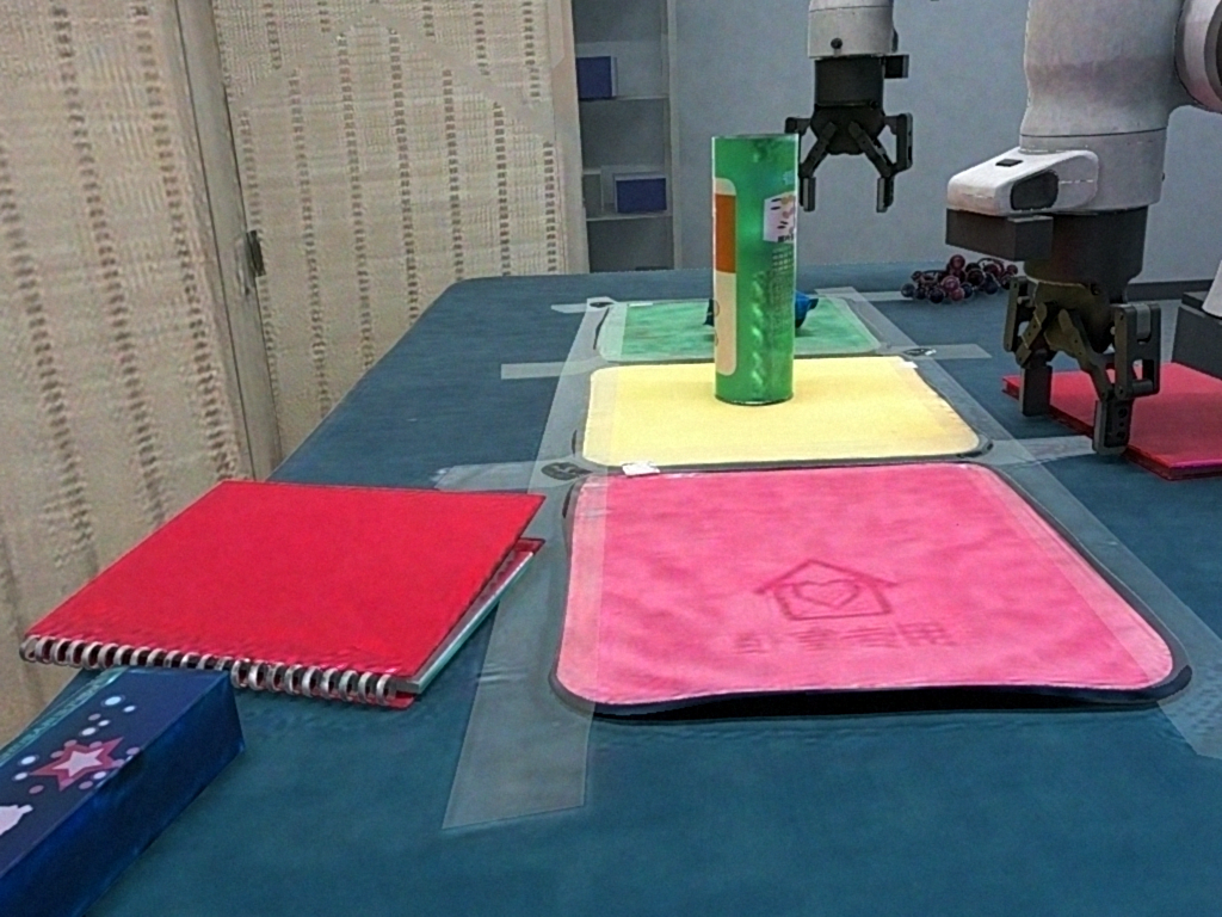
Whats the length of the green chip can near (766, 250)
Report lengths in cm.
Answer:
About 21.1 centimetres.
Before I do anything, I need to know how wide the green chip can near (766, 250) is. Report lengths in cm.
Answer:
About 6.5 centimetres.
Compute the norm of the vector from the mat near (1111, 577) to the green chip can near (766, 250). Report lengths in cm.
Answer:
About 37.9 centimetres.
What distance is the green chip can near (766, 250) from the camera at in cm?
Answer:
About 81.4 centimetres.
